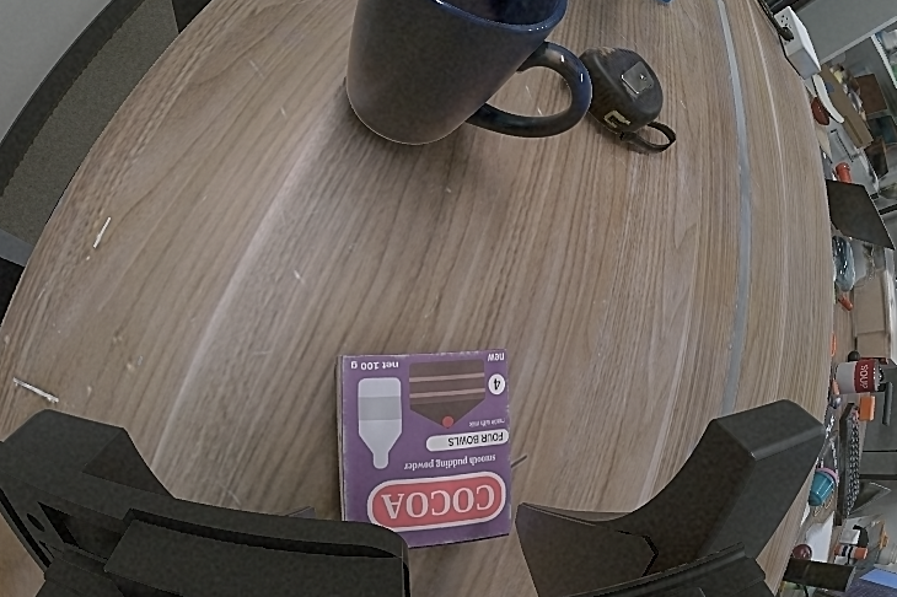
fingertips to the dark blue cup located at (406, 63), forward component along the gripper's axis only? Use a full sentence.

For the fingertips to be even with the dark blue cup located at (406, 63), the arm must advance 6.3 cm.

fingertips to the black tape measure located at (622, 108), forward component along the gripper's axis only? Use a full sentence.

For the fingertips to be even with the black tape measure located at (622, 108), the arm must advance 16.0 cm.

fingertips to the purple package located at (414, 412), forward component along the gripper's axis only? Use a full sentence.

For the fingertips to be even with the purple package located at (414, 412), the arm must advance 3.8 cm.

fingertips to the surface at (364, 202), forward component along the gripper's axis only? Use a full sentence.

For the fingertips to be even with the surface at (364, 202), the arm must advance 10.9 cm.

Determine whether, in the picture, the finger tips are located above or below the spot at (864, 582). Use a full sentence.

The finger tips appear above the spot at (864, 582) in the picture.

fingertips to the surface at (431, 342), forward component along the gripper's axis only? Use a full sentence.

For the fingertips to be even with the surface at (431, 342), the arm must advance 8.6 cm.

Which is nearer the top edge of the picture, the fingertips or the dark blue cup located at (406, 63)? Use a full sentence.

The dark blue cup located at (406, 63) is nearer the top of the picture than the fingertips.

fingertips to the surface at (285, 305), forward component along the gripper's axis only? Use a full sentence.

For the fingertips to be even with the surface at (285, 305), the arm must advance 7.5 cm.

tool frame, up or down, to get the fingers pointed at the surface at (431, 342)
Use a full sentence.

In gripper coordinates, pointing straight at the surface at (431, 342) requires the gripper to move up.

